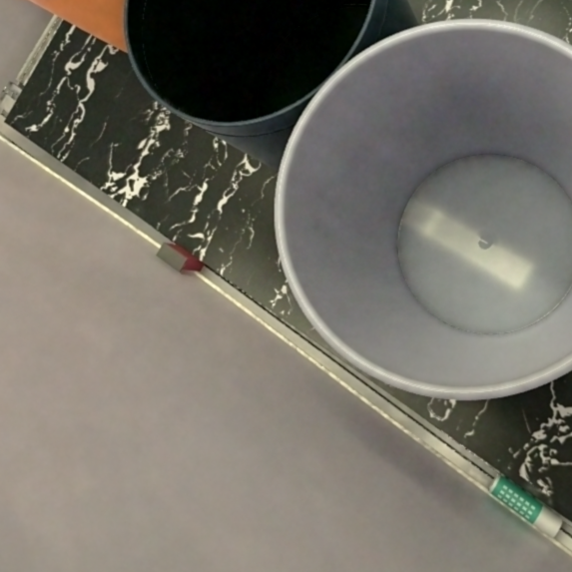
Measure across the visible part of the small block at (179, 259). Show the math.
Real size ≈ 5.4 cm
Edges: (160, 246), (196, 271)
Apparent size = √((196 - 160)² + (271 - 246)²) = 44 px
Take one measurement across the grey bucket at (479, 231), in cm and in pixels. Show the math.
Real size ≈ 24.5 cm
Edges: (469, 19), (469, 400)
Apparent size = 400 - 19 = 381 px
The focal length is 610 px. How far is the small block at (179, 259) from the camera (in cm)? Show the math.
Depth = focal length × real size / apparent size = 610 × 5.4 / 44 = 74.9 cm
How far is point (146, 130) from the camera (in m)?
0.80
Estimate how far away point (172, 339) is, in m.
0.52
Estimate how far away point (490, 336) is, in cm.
60.2
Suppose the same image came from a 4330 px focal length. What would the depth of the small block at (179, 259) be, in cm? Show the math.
Depth = focal length × real size / apparent size = 4330 × 5.4 / 44 = 531.4 cm
